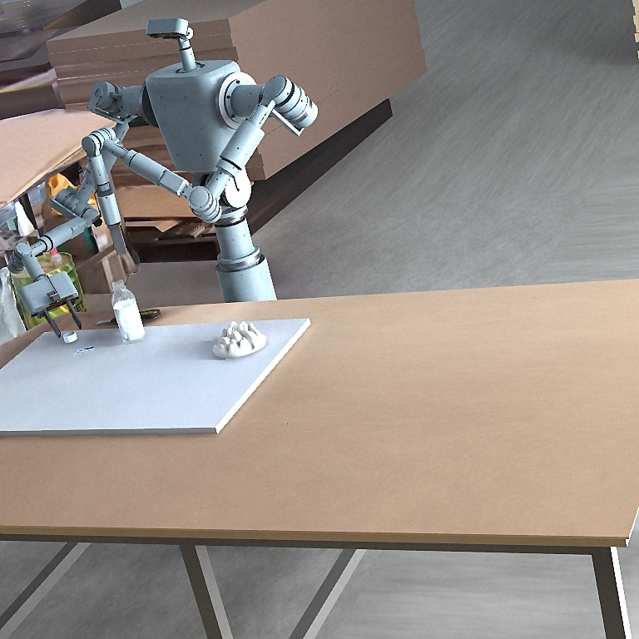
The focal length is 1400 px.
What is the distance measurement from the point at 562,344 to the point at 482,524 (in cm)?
80.7

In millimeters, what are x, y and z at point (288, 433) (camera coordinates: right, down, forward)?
(-74, 273, 3351)

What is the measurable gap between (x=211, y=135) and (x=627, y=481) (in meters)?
1.820

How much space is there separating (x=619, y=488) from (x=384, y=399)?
0.760 m

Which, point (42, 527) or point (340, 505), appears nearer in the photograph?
point (340, 505)

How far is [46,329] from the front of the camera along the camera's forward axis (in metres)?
4.393

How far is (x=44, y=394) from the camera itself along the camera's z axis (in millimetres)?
3863

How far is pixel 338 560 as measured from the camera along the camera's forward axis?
3.882 metres

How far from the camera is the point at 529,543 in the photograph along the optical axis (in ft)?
8.991

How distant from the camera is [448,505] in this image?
288.7 centimetres

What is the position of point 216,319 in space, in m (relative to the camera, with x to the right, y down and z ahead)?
(-0.303, -0.001, 4.147)

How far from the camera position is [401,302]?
3.945m

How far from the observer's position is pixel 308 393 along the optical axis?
11.583 feet

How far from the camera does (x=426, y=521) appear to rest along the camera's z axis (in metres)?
2.850

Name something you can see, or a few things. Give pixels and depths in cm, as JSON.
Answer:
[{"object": "clear plastic bottle", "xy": [128, 307], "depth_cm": 402.0}, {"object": "crumpled rag", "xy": [238, 342], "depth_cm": 381.6}]

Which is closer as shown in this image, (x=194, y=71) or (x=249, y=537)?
(x=249, y=537)

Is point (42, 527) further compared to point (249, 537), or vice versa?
point (42, 527)

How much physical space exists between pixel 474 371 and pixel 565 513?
729mm
